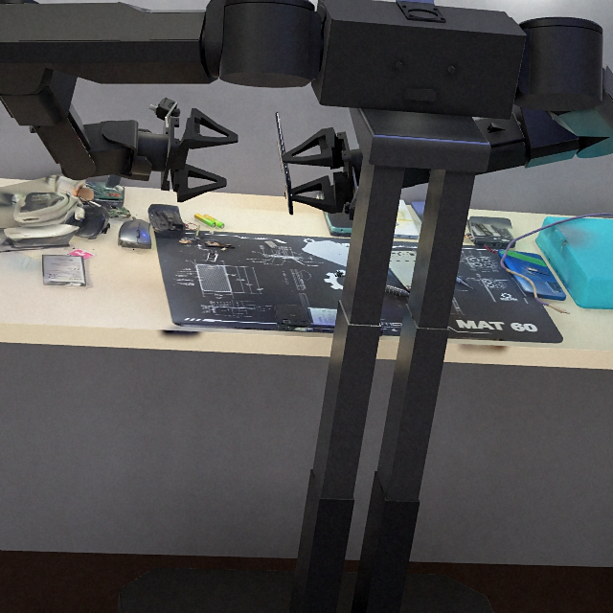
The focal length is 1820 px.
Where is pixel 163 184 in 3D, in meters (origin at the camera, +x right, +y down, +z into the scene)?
(-0.216, -0.184, 2.747)

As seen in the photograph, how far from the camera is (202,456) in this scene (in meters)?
3.346

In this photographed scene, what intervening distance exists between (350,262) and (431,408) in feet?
0.771

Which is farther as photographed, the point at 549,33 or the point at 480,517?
the point at 480,517

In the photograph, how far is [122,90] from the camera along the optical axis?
3.014 m

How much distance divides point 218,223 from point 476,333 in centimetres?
49.6

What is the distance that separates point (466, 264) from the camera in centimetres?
296.9

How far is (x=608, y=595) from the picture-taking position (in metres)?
3.504

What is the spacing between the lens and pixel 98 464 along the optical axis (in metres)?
3.321

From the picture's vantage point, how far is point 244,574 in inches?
116.72

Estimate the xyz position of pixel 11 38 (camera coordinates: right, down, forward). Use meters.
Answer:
(-0.394, -0.357, 2.431)

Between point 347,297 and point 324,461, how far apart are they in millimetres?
242

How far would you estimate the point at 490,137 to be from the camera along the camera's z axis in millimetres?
2763

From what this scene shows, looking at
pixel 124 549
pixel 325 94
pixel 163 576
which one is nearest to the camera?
pixel 325 94

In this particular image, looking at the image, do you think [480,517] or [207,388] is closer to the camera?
[207,388]

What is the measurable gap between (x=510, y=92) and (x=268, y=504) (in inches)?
49.17

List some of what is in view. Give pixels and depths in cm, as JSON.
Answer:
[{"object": "black plastic shell", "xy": [170, 224], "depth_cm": 292.5}, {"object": "black repair mat", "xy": [244, 293], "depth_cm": 275.8}]

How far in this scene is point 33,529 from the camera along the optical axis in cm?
336.2
